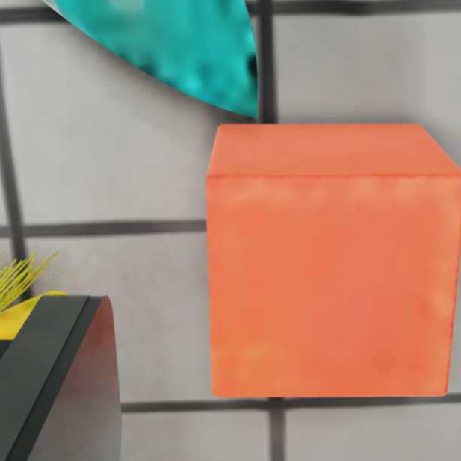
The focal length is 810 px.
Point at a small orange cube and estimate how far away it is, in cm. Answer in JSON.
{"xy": [354, 253], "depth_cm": 11.4}
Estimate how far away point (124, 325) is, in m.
0.16
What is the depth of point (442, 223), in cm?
11.2
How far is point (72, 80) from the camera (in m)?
0.14
